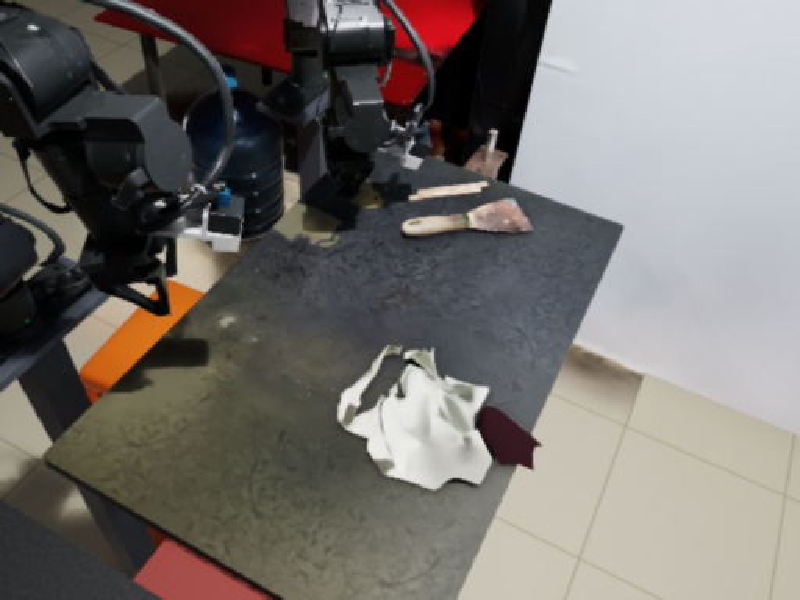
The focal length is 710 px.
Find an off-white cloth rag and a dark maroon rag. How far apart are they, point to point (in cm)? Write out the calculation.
Off-white cloth rag: pixel (411, 417), depth: about 79.1 cm
Dark maroon rag: pixel (511, 447), depth: about 78.3 cm
Gap across the image: about 11.5 cm
Depth gap = 79.1 - 78.3 = 0.8 cm
Total distance = sqrt(gap across the image^2 + depth gap^2) = sqrt(11.5^2 + 0.8^2) = 11.5 cm
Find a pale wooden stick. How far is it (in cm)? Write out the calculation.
Position in the image: (464, 189)
Opposite edges: (409, 196), (488, 185)
Span in pixels = sqrt((488 - 409)^2 + (196 - 185)^2) = 80 px
Actual span: about 13.0 cm
Depth = focal length * actual span / span in pixels = 710 * 13.0 / 80 = 115.4 cm
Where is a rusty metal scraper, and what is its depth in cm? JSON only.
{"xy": [505, 213], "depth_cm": 106.4}
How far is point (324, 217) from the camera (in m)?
1.042
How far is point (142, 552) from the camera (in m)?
1.298
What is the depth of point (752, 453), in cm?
181.4
